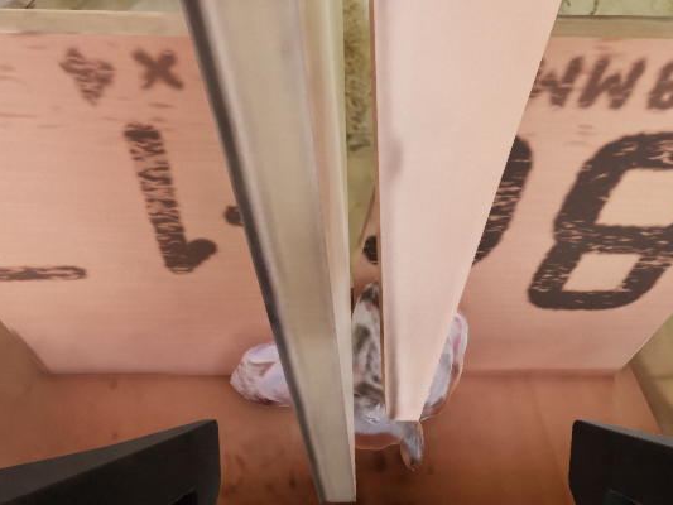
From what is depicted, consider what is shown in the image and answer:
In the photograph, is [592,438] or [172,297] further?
[172,297]

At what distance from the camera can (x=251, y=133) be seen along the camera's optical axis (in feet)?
0.35

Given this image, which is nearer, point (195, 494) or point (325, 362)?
point (195, 494)

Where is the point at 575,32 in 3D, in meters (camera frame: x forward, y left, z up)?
(0.217, -0.097, 0.090)

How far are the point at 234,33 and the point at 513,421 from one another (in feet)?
1.32

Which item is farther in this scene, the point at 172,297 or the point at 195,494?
the point at 172,297

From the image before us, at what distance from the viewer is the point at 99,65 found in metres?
0.23

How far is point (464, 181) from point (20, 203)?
262 millimetres

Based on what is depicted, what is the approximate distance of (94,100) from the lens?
0.784 ft

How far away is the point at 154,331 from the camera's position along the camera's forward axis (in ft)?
1.27

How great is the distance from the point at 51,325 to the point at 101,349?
4.1 centimetres

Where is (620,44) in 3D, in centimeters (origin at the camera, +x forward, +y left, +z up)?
(21.7, -11.6, 8.5)

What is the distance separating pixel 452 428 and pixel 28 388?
0.33 m

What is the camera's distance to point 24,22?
0.22 metres

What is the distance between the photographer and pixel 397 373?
0.428ft

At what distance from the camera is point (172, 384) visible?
17.07 inches

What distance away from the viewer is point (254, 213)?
0.410 feet
